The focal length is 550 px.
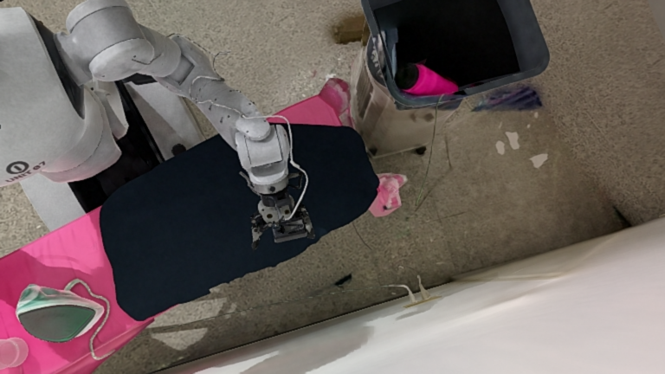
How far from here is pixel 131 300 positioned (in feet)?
4.445

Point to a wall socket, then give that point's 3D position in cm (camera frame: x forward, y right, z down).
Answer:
(425, 297), at (165.1, 28.1, 33.4)

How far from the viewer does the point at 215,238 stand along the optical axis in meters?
1.398

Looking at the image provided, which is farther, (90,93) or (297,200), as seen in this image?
(297,200)

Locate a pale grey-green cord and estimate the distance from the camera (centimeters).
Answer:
[74,282], 133.9 centimeters

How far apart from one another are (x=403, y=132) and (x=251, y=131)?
0.947 meters

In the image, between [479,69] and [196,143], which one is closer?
[479,69]

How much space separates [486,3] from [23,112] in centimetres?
114.7

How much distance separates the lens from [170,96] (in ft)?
6.235

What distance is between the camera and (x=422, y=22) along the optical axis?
144.0 centimetres

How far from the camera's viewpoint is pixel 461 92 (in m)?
1.360

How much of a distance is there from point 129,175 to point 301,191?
2.613 feet

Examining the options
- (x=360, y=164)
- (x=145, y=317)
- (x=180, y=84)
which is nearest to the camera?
(x=180, y=84)

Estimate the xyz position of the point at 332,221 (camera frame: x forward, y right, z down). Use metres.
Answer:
(1.432, -0.001, 0.090)

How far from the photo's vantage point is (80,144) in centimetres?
118.4

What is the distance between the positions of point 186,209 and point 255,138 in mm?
422

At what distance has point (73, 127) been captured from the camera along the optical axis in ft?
3.191

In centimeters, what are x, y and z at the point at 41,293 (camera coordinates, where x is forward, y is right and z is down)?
(118.5, -63.2, 23.2)

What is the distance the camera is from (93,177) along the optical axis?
202.7cm
